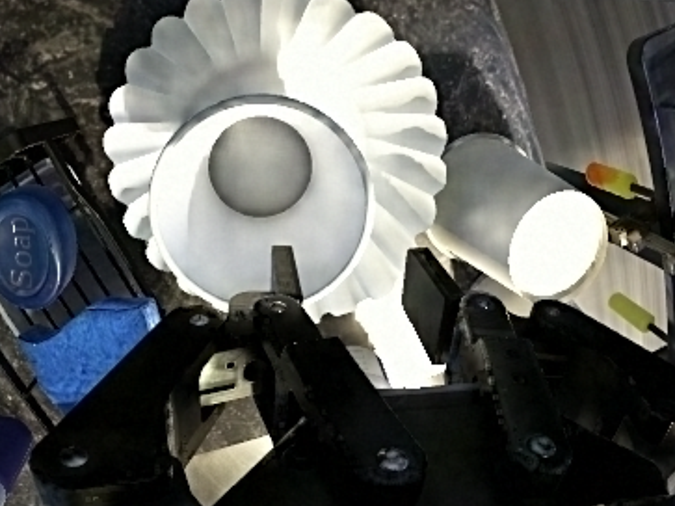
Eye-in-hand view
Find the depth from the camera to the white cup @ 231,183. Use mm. 296 mm
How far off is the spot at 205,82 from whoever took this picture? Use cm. 29.8 cm
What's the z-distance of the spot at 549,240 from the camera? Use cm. 25.3 cm
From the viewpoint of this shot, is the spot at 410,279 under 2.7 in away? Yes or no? no
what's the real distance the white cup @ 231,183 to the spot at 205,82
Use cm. 6.5 cm
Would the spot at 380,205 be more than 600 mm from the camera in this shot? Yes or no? no
